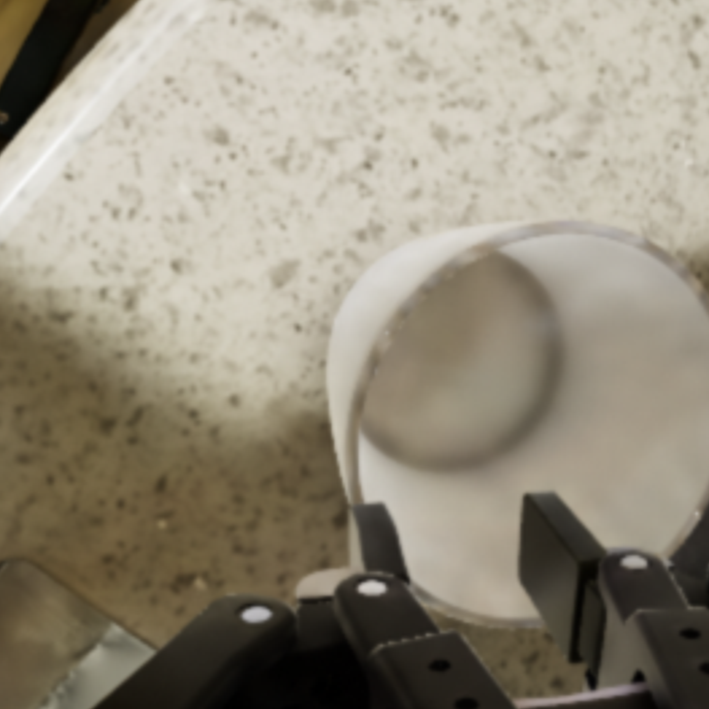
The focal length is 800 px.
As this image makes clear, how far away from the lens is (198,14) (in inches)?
9.65

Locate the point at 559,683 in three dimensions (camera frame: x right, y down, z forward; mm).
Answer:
(92, 147, 329)

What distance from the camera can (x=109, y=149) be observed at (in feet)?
0.817

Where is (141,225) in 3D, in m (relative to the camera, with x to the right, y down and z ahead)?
(-0.071, -0.043, 0.256)

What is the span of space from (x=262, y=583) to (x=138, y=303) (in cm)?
11.4

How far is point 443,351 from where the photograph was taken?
0.901ft

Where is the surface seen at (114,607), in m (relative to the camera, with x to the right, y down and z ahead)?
(-0.091, 0.096, 0.283)

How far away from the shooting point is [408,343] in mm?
272

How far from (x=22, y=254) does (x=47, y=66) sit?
800mm

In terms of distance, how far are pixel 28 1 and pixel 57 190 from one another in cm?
93.2

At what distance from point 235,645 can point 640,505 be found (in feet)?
0.514

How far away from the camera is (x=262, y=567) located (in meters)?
0.290

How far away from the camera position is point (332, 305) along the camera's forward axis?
0.274m

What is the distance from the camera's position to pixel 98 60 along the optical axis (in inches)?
9.65

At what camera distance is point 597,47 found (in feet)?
0.893

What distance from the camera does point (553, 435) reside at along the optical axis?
27.4 cm
